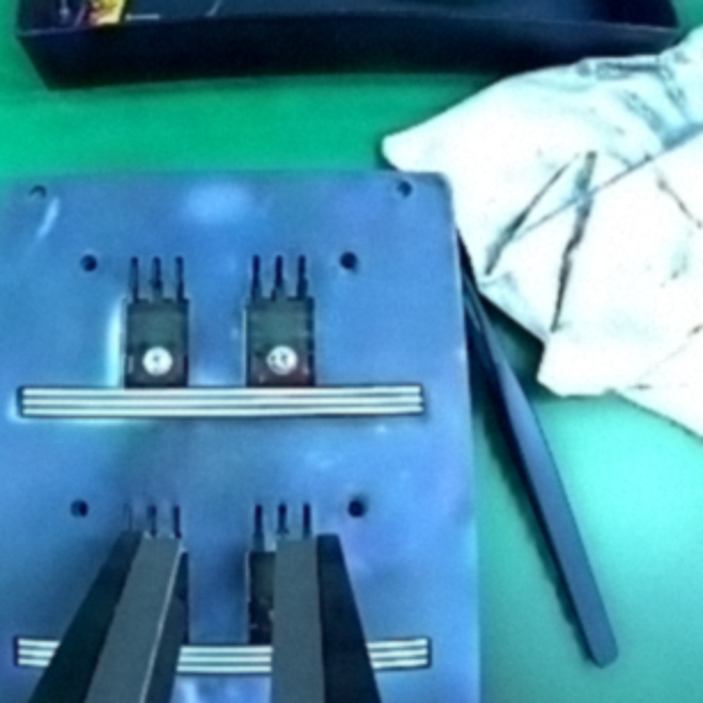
If I'm looking through this camera, how far away is the black tray at (573, 3)? Answer: approx. 0.262 meters
Depth of the rectangular plate at (175, 223) from the viewer? Answer: approx. 0.176 meters
Is the surface at (345, 354) more in the foreground than the black tweezers at (506, 403)? Answer: yes
Report the depth value at the white cloth at (573, 182). Answer: approx. 0.233 meters
Taking 0.6 meters as the threshold, is the surface at (428, 40) beyond it from the camera? Answer: no
Estimate how far from the lens the surface at (40, 658) is. Answer: approx. 0.153 meters
Say the depth of the surface at (159, 552). Answer: approx. 0.131 meters
